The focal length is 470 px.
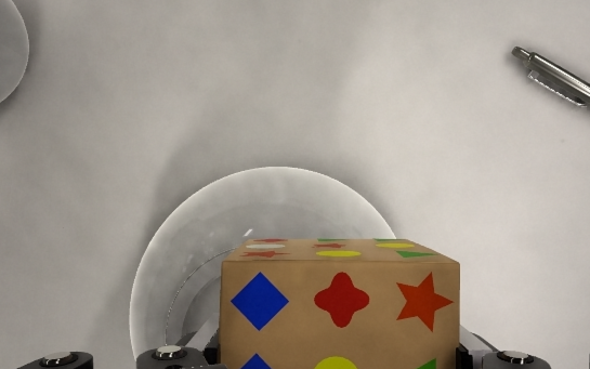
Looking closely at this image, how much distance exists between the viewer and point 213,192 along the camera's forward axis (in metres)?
0.224

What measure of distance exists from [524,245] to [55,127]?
0.280 m

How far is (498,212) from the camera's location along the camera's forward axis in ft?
0.865

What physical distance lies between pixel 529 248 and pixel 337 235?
0.131m

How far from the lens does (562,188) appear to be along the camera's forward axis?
0.862ft

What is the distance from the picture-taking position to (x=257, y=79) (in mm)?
274

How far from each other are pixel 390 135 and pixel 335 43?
0.063m

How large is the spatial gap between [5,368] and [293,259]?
252 millimetres

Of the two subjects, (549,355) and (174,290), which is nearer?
(174,290)

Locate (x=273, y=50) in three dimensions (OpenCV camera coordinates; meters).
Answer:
(-0.013, -0.079, 0.274)

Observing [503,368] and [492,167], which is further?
[492,167]

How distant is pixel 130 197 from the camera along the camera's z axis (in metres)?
0.274

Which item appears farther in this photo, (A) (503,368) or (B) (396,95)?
(B) (396,95)

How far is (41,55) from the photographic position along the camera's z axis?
281mm

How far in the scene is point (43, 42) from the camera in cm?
28.1

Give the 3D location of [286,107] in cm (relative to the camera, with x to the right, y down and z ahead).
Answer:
(-0.5, -4.5, 27.2)

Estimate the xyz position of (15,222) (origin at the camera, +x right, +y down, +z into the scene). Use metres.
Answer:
(-0.162, 0.022, 0.276)

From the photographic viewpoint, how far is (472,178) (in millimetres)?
265

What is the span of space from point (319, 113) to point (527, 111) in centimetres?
12.0

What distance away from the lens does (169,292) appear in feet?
0.643

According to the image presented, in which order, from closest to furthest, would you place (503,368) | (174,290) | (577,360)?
(503,368) < (174,290) < (577,360)

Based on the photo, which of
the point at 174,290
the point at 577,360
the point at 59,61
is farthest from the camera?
the point at 59,61

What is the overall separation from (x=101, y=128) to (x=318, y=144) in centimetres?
12.8
